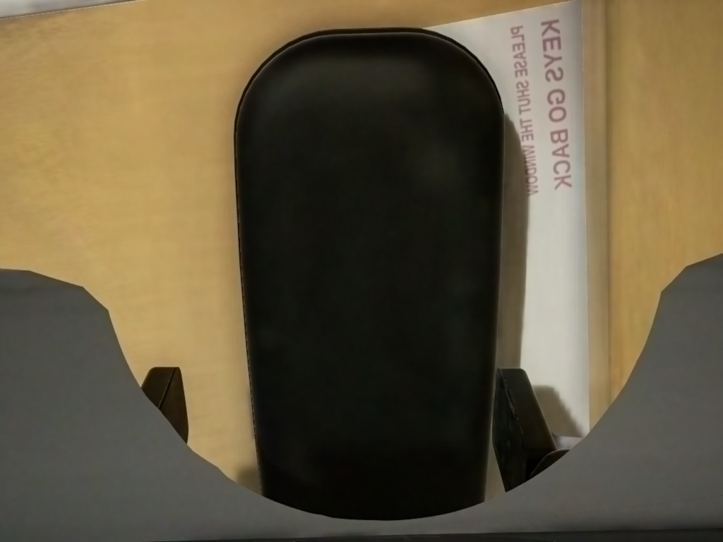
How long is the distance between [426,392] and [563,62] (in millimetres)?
95

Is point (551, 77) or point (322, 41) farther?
point (551, 77)

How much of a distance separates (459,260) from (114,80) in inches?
4.01

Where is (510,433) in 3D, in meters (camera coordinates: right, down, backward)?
(0.033, 0.036, -0.165)

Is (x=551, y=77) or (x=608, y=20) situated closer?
(x=608, y=20)

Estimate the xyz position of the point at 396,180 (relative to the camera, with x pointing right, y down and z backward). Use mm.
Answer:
(8, -21, -172)

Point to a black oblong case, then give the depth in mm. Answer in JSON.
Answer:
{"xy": [419, 173], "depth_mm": 172}

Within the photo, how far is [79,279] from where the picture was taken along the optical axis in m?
0.216

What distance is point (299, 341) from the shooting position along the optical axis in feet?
0.606

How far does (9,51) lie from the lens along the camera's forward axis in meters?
0.194

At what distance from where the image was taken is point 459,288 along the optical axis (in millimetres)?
182

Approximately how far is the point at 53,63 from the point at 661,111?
0.496ft

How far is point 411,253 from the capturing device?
17.8 centimetres

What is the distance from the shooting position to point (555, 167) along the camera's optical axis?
0.211m

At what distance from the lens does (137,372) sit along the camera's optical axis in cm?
22.7

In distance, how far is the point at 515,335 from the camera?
22.8 centimetres

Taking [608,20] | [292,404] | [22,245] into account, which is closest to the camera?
[608,20]
